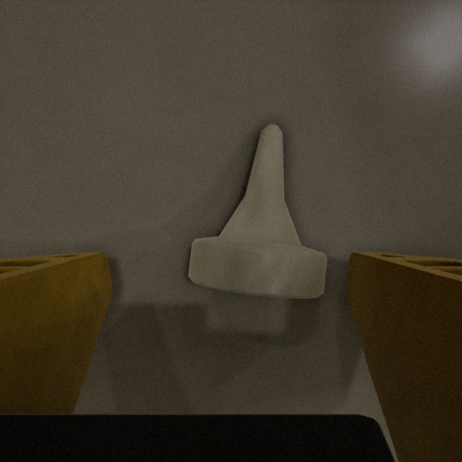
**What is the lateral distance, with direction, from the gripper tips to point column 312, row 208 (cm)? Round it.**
Right by 3 cm

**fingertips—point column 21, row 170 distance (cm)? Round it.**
About 8 cm

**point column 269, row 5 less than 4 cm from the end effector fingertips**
No

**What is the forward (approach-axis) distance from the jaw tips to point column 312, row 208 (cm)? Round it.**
About 2 cm

